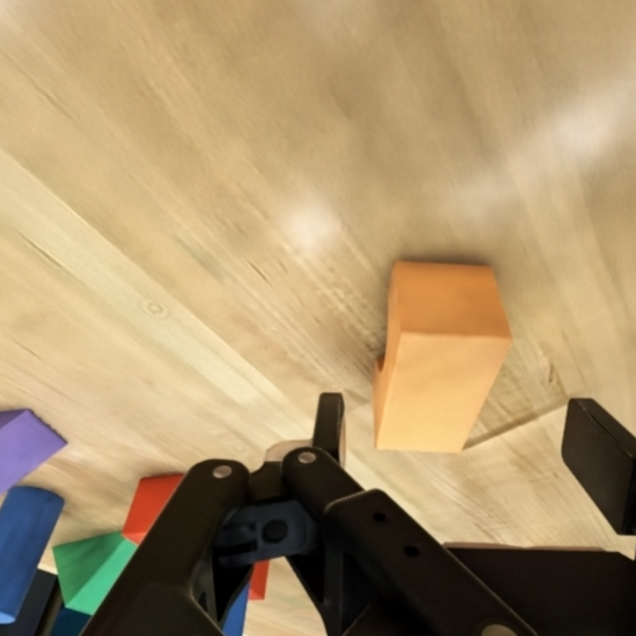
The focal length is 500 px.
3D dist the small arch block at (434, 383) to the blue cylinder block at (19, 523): 30.7 cm
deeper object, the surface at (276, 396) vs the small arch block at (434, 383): The surface at (276, 396)
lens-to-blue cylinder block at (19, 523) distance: 33.2 cm
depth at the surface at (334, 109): 14.9 cm
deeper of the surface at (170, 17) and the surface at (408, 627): The surface at (170, 17)
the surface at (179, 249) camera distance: 19.1 cm
